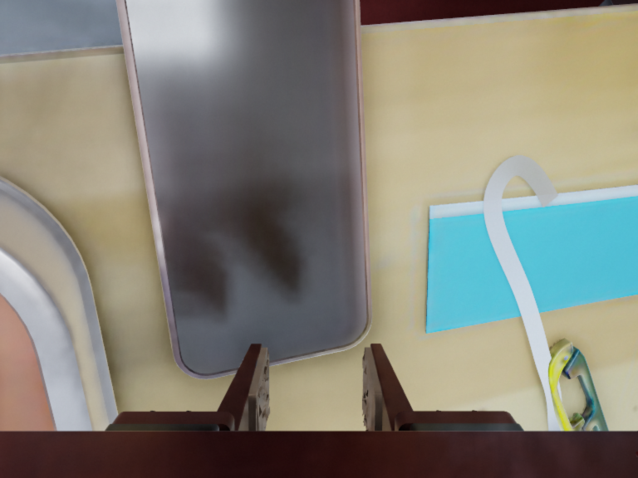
Please give the horizontal and the vertical move that line up the jaws with the long turquoise strip @ (x=587, y=266).
Answer: right by 12.6 centimeters / up by 1.8 centimeters
Please say if the surface at (x=75, y=282) is on the left or right of the tool.
Answer: left
Is the TCP nearer the surface at (x=228, y=251) or the surface at (x=157, y=102)?
Answer: the surface at (x=228, y=251)
How far past the fingertips, in the pointing direction, is the long turquoise strip @ (x=587, y=266)?
Answer: 9.2 centimeters
How far in front of the tool tip does the surface at (x=75, y=282) sit along the approach axis, ignoring sideways offset?
Answer: 1.1 centimeters
Tell me whether the surface at (x=75, y=282) is above or below the gripper axis in the wrist view, and how far.
Answer: up by 3.0 centimeters
